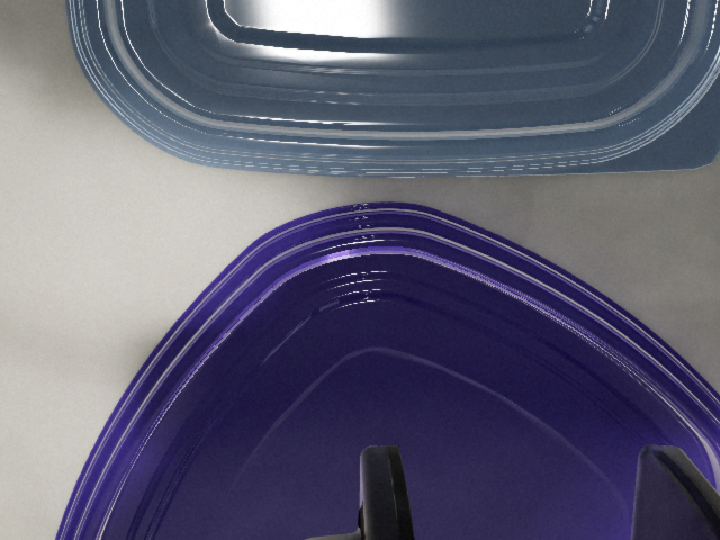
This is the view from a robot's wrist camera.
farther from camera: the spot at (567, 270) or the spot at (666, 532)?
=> The spot at (567, 270).
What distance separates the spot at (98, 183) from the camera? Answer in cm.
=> 23.7 cm.
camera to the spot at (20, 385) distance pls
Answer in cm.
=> 24.9 cm.
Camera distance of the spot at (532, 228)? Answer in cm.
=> 24.6 cm.
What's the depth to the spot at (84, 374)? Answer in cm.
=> 24.9 cm.
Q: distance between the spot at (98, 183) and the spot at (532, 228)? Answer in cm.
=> 10.8 cm.
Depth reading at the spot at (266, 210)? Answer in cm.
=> 24.1 cm.
